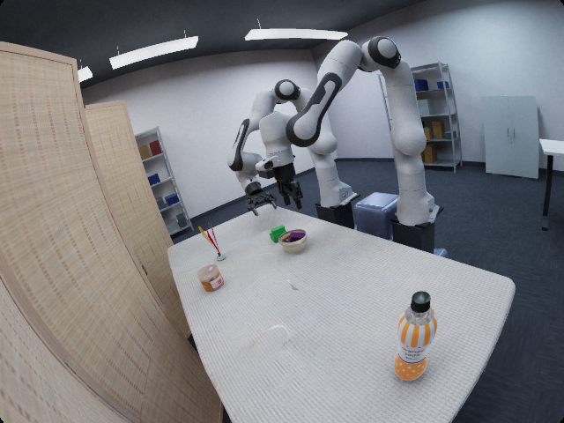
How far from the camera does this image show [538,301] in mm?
807

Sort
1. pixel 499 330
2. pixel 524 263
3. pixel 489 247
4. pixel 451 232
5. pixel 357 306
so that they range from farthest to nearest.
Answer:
pixel 451 232, pixel 489 247, pixel 524 263, pixel 357 306, pixel 499 330

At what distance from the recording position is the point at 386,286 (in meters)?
0.603

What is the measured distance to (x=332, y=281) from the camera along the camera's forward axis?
0.698 meters

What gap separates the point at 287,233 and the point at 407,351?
715mm

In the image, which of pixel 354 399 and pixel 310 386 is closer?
pixel 354 399

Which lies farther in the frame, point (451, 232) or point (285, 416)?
point (451, 232)

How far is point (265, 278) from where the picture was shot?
31.83 inches

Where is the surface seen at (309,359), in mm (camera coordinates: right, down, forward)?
(61, 324, 459)

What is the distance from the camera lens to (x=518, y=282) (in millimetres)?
1021

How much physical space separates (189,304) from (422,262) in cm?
78.2

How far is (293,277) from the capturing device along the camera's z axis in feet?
2.540

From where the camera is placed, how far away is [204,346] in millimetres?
555

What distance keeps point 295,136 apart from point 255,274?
1.633ft

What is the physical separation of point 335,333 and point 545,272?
1826mm

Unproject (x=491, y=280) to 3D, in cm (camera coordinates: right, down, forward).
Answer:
(56.5, 18.7, 45.7)

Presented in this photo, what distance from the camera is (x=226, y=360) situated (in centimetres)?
49.8
